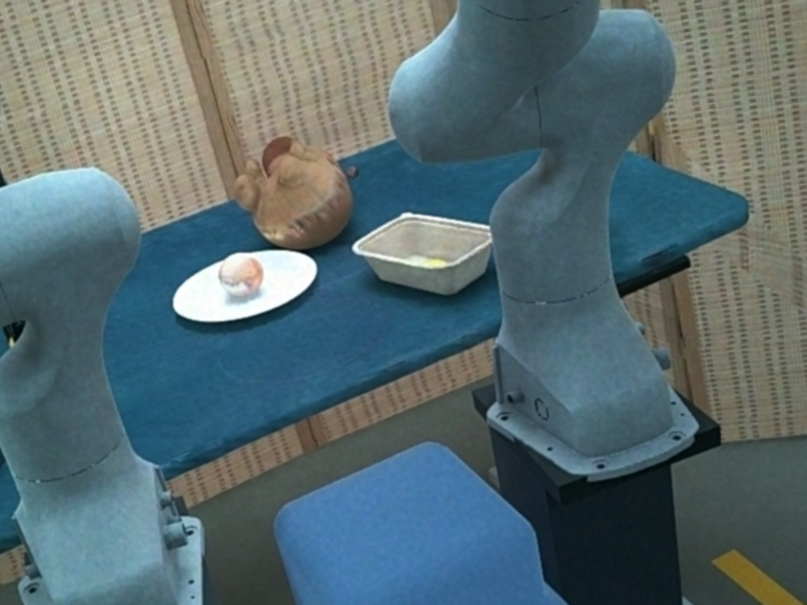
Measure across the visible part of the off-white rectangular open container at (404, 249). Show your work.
True size ≈ 18.4 cm
Opposite edges: (357, 241), (486, 263)
Size in pixels = sqrt((486 - 357)^2 + (263 - 241)^2) = 131 px
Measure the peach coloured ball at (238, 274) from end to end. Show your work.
True size ≈ 6.4 cm
Opposite edges: (218, 274), (264, 274)
Size in pixels = 264 - 218 = 46 px
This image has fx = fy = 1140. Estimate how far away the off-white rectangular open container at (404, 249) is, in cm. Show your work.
Depth = focal length * true size / size in pixels = 1140 * 18.4 / 131 = 160.1 cm
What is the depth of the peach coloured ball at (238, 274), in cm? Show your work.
Depth = focal length * true size / size in pixels = 1140 * 6.4 / 46 = 158.6 cm
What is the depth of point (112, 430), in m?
1.03
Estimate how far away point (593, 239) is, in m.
1.06
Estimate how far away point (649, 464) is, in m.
1.07
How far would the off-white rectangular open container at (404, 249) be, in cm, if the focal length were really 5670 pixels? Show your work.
Depth = focal length * true size / size in pixels = 5670 * 18.4 / 131 = 796.4 cm
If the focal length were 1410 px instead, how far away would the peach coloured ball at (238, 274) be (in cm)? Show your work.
Depth = focal length * true size / size in pixels = 1410 * 6.4 / 46 = 196.2 cm
